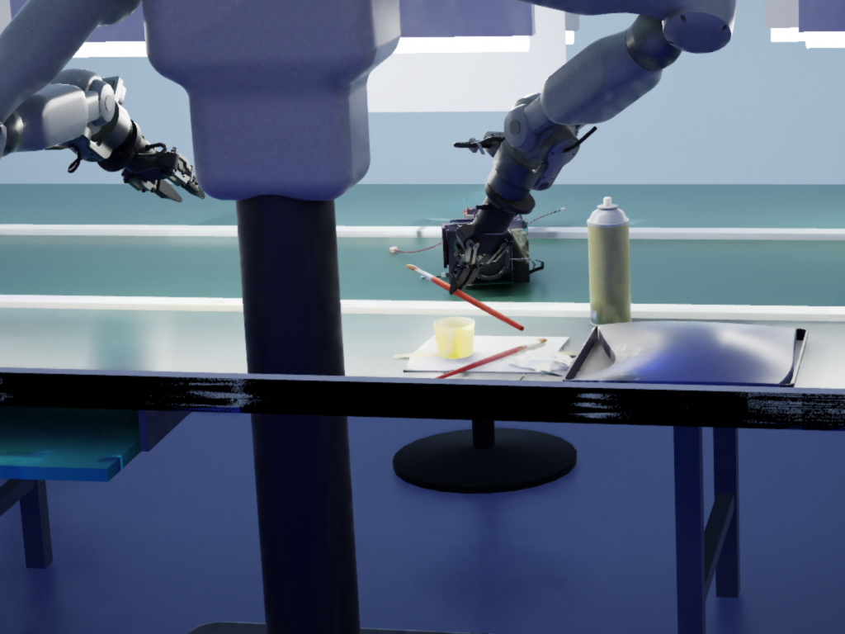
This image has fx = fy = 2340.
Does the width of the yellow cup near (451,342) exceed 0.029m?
Yep.
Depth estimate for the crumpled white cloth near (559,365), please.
3.36m.
